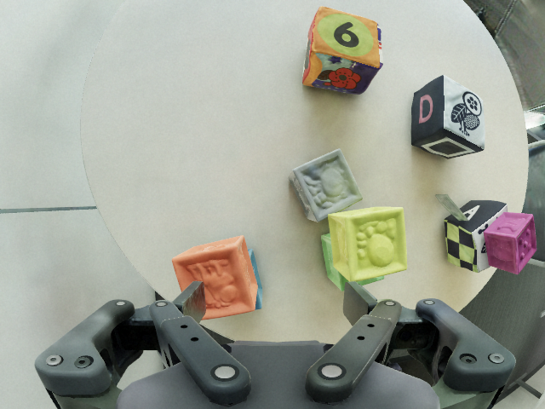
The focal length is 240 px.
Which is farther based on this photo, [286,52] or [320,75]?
[286,52]

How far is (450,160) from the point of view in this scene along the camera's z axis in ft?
0.94

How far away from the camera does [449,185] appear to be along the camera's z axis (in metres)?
0.29

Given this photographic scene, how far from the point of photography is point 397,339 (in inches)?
3.19

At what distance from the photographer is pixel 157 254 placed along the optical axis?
0.898 feet

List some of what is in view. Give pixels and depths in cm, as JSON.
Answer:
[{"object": "yellow block", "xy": [358, 240], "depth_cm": 17.5}, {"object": "pink block", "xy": [515, 233], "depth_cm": 16.0}, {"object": "grey block", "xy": [331, 183], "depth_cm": 22.5}, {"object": "multicoloured number block", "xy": [349, 43], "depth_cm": 19.7}, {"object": "picture block", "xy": [458, 112], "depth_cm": 20.4}, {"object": "orange block", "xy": [223, 285], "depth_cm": 16.8}]

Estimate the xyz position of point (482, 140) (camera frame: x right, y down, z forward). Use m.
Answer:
(0.264, -0.081, 0.204)

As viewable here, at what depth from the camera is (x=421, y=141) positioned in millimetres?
254

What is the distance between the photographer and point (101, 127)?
0.27 m

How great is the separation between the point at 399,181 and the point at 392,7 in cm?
33.5

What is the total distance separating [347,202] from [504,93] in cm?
50.5

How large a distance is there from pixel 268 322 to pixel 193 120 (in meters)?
0.28

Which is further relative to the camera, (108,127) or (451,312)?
(108,127)

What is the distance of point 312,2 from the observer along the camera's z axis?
0.28 meters

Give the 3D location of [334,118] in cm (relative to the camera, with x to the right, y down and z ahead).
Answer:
(7.9, -10.9, 28.0)

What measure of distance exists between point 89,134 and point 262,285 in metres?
0.33

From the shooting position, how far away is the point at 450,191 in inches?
11.28

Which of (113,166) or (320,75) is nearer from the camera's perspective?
(320,75)
